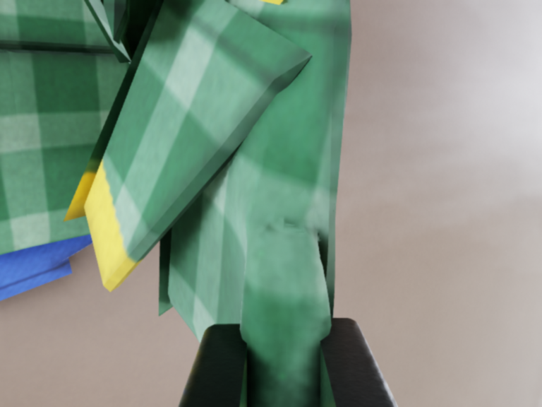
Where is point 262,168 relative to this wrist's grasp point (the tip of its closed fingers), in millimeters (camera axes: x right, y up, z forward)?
(-3, 32, 6)

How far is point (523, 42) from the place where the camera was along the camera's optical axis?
1.866 feet

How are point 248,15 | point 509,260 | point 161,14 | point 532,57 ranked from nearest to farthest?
point 248,15 → point 161,14 → point 532,57 → point 509,260

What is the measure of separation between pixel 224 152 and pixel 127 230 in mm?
37

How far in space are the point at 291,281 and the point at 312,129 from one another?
25 mm

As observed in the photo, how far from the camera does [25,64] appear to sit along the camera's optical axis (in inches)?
7.53

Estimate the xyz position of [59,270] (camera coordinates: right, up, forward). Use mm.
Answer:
(-95, -30, 225)

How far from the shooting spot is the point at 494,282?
24.79 inches

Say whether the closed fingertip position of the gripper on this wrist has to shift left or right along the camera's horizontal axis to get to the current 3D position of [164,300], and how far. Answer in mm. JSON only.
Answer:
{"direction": "left", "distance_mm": 32}

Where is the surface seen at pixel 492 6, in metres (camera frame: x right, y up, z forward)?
(0.222, 0.198, 0.503)

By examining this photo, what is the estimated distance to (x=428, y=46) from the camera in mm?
435

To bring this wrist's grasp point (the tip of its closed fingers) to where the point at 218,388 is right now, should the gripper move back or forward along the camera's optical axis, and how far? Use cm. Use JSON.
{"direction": "back", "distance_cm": 2.2}

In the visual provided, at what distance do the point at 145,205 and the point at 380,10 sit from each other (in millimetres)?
326

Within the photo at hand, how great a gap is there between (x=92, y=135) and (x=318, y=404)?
0.601 feet

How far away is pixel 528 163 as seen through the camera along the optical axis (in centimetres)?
64.3

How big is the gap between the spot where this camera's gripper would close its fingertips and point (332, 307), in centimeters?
1.3

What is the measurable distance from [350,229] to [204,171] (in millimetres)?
316

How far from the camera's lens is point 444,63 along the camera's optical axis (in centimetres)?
45.8

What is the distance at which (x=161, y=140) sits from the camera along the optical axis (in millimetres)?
108

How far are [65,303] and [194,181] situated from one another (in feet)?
0.597

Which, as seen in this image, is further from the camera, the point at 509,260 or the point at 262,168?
the point at 509,260

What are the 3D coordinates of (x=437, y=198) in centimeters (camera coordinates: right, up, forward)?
(16.4, 0.5, 49.2)

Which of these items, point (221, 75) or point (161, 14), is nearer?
point (221, 75)

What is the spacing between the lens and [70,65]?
204mm

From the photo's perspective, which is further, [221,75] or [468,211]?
[468,211]

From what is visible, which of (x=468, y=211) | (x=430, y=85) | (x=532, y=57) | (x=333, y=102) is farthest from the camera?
(x=532, y=57)

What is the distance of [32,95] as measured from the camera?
0.195 meters
